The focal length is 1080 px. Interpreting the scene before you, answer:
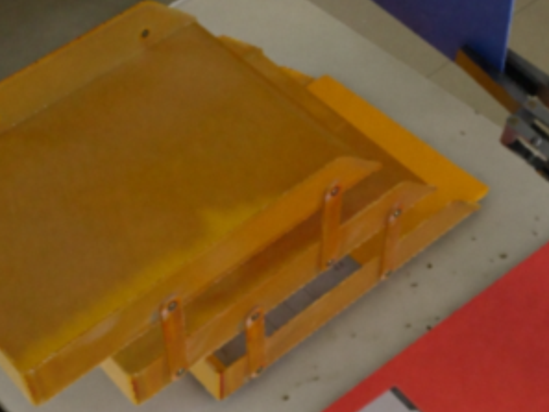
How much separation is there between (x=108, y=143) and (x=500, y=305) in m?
0.405

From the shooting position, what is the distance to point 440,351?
1.009 m

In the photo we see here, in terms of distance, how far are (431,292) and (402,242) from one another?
65mm

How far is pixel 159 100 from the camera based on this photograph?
0.963m

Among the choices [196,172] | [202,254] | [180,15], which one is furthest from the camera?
[180,15]

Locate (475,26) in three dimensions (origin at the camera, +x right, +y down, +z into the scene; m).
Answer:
(0.150, -0.134, 0.820)

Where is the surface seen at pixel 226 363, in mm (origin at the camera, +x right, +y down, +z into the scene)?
(-44, 143, 983)

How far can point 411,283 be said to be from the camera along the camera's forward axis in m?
1.066

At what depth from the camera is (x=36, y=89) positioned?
941mm

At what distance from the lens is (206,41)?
101.0cm

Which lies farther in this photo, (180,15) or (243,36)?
(243,36)

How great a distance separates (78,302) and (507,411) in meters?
0.399

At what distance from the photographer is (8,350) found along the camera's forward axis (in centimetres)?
80.1

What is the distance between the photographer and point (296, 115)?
948 mm

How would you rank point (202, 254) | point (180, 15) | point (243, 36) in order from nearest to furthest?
point (202, 254)
point (180, 15)
point (243, 36)

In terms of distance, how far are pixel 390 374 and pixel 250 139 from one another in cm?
25.5

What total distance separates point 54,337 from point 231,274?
0.197m

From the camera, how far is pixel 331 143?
927mm

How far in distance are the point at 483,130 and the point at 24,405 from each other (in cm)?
57.3

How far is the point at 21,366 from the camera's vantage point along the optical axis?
79.2 centimetres

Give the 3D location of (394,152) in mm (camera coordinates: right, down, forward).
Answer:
(127, -56, 1154)

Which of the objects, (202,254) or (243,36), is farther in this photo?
(243,36)
